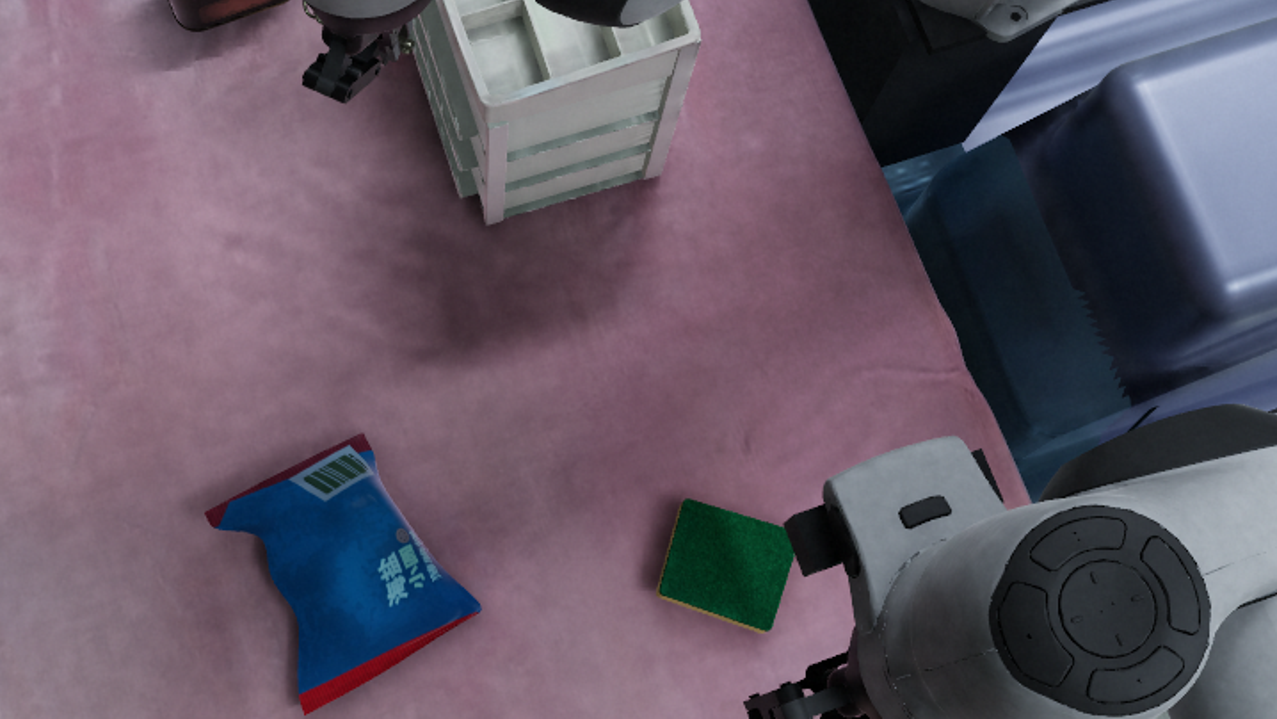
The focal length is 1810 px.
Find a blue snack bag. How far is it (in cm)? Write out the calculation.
Location: (370, 566)
Opposite edges: (295, 465), (395, 665)
Apparent size = sqrt((395 - 295)**2 + (665 - 465)**2) = 224 px
Real size ~ 14.7 cm
Depth = focal length * real size / apparent size = 1810 * 14.7 / 224 = 118.8 cm
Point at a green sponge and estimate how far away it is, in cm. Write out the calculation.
Location: (740, 557)
Opposite edges: (667, 548), (785, 584)
Apparent size = sqrt((785 - 667)**2 + (584 - 548)**2) = 123 px
Real size ~ 8.2 cm
Depth = focal length * real size / apparent size = 1810 * 8.2 / 123 = 120.7 cm
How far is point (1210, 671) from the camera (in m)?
0.650
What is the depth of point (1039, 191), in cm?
149.8
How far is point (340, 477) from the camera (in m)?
1.195
